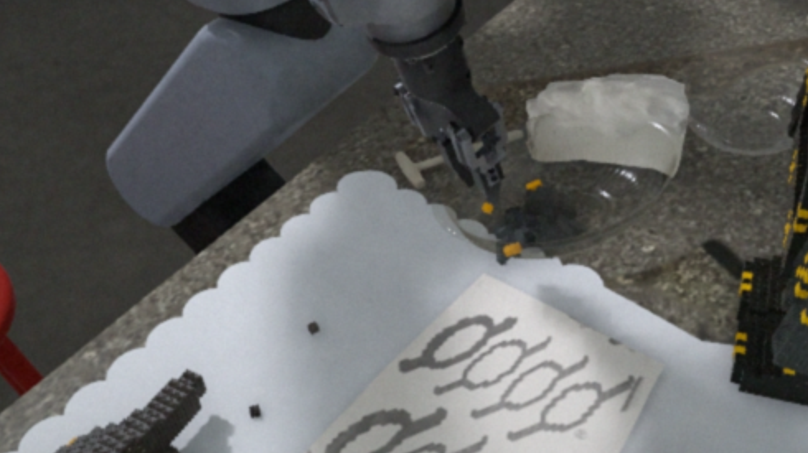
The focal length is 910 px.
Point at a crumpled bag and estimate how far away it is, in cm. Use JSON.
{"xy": [632, 109], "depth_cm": 87.4}
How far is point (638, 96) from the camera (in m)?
0.868
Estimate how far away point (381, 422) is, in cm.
68.6
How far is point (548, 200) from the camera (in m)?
0.856
